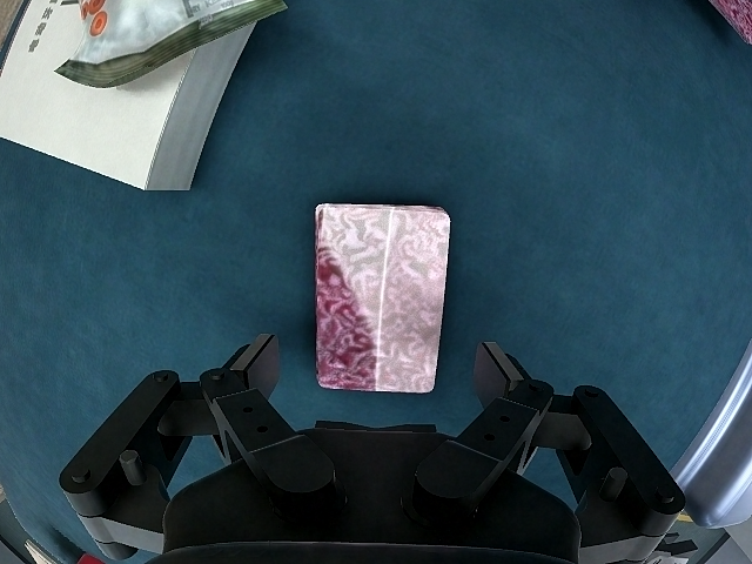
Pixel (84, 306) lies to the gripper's left.
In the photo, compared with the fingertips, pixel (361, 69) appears higher.
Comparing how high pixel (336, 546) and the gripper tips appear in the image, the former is lower.
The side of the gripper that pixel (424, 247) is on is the right.
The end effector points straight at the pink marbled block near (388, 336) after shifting 0.005 m right and 0.005 m up.
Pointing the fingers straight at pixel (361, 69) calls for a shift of 0.008 m left and 0.130 m up.
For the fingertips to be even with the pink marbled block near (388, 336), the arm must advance 0.010 m.
